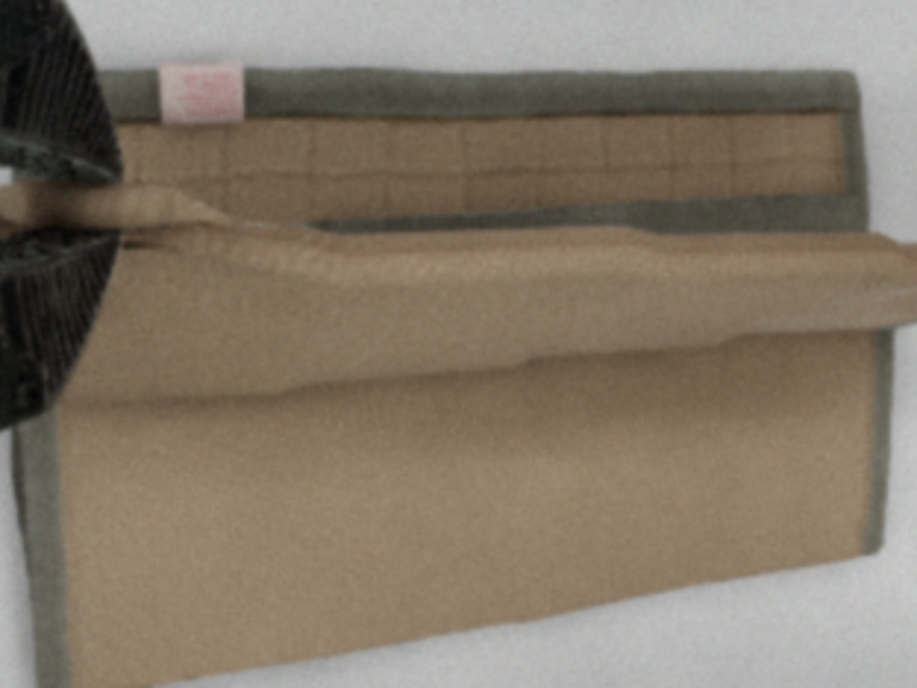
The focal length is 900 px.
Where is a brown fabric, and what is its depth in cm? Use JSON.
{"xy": [486, 442], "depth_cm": 32.4}
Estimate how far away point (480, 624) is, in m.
0.335
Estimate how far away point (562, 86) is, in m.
0.340
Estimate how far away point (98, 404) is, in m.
0.281
